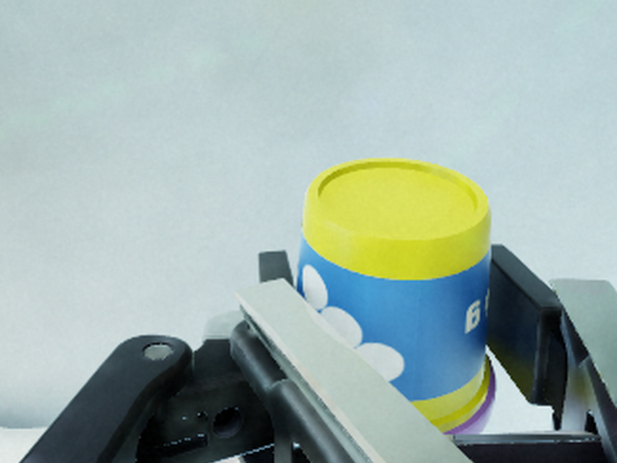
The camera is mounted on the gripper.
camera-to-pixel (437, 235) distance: 130 mm.
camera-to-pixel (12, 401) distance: 260 mm.
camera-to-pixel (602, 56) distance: 207 mm.
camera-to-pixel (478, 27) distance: 193 mm.
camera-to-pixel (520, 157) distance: 227 mm.
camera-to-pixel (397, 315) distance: 136 mm.
